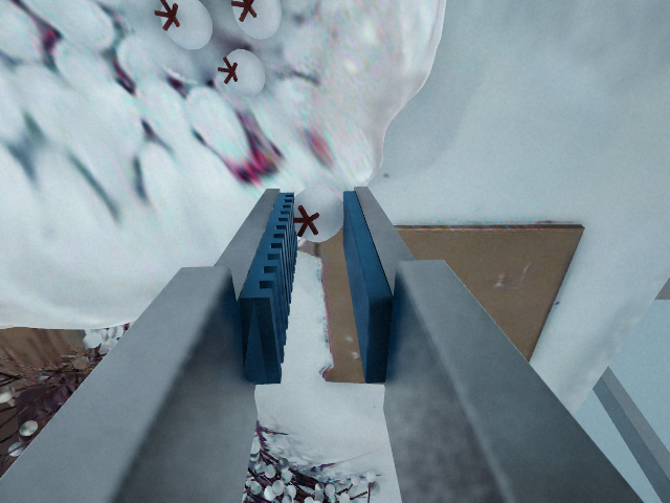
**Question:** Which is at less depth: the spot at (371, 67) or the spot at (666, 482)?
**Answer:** the spot at (371, 67)

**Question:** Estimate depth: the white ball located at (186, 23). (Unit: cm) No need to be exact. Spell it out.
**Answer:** nine centimetres

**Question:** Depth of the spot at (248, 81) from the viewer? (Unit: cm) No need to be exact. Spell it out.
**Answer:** eleven centimetres

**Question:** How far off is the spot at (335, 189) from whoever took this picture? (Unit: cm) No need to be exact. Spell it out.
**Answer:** eleven centimetres

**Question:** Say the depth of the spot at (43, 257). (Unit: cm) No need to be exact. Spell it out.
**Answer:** eight centimetres

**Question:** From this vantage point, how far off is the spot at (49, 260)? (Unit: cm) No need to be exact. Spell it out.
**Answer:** eight centimetres

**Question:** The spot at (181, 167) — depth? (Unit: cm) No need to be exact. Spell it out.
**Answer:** eleven centimetres

